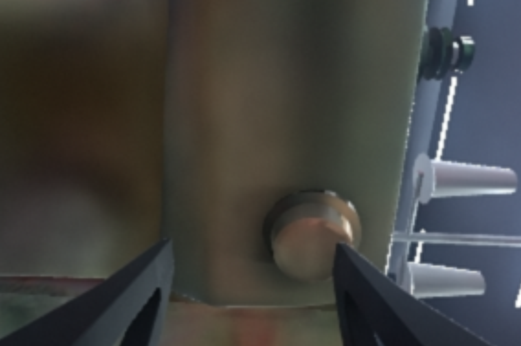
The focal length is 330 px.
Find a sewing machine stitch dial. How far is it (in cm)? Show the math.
Location: (314, 227)
Endpoints: (279, 268), (342, 196)
Span in pixels = √((342 - 279)² + (268 - 196)²) = 96 px
Real span ≈ 3.7 cm
Depth = focal length · real span / span in pixels = 330 · 3.7 / 96 = 12.7 cm
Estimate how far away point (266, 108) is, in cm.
11.9
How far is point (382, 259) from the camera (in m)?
0.144
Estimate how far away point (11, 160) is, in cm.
13.5
